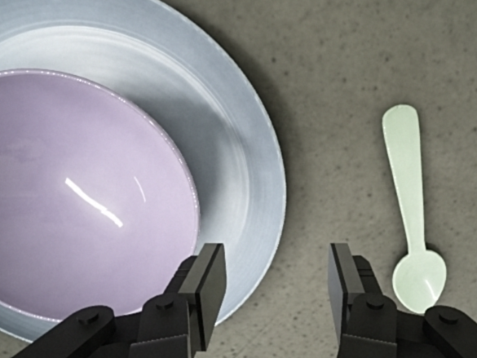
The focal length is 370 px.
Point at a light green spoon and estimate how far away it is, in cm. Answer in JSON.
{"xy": [427, 272], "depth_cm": 28.4}
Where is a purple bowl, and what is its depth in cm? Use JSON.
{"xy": [28, 222], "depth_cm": 22.4}
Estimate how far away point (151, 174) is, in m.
0.226
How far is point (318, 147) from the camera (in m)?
0.246
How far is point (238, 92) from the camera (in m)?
0.218
